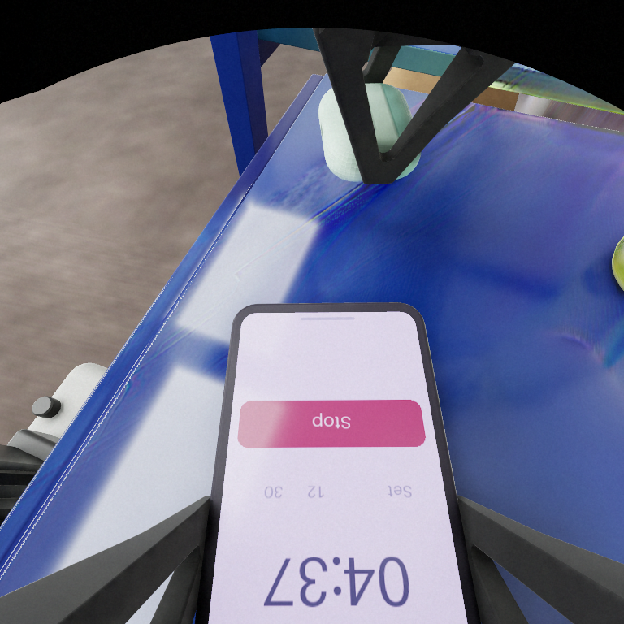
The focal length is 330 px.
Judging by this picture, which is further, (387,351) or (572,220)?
(572,220)

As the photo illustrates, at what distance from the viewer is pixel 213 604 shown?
0.092 metres

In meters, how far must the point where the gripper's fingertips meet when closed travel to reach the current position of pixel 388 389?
0.045

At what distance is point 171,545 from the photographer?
0.257 ft

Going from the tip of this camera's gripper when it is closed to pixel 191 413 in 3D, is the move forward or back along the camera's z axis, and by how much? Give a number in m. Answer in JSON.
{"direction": "forward", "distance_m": 0.042}

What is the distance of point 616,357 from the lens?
0.169 meters

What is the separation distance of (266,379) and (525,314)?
0.479 feet

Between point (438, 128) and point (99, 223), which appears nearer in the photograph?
point (438, 128)

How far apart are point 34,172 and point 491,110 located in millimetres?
1681

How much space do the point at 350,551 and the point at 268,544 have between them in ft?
0.080

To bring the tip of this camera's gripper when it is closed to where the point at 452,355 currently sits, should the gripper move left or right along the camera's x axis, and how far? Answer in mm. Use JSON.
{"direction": "right", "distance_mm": 64}

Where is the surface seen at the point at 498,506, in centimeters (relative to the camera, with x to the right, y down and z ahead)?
(7.7, 8.0, 13.7)

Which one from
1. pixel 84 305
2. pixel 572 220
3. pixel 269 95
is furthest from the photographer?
pixel 269 95

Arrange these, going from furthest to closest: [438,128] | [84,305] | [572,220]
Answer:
[84,305] > [572,220] > [438,128]

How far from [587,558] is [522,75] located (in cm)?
39.2

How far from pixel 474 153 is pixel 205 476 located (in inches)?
10.58

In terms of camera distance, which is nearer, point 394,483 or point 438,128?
point 394,483

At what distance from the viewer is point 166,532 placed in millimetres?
78

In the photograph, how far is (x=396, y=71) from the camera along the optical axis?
0.912 meters

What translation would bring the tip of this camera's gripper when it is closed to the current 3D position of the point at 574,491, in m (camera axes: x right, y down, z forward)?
(0.104, 0.009, 0.029)

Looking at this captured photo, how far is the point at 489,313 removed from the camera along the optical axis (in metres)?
0.180

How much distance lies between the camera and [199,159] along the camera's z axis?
137.4 centimetres

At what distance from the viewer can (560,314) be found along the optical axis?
0.181m

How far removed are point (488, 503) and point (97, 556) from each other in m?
0.140

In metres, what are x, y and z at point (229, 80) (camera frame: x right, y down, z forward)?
(-0.085, -0.237, 0.341)

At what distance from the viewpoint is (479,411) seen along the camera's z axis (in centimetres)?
15.5

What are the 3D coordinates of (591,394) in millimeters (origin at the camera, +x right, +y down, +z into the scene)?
(135, 40, 160)
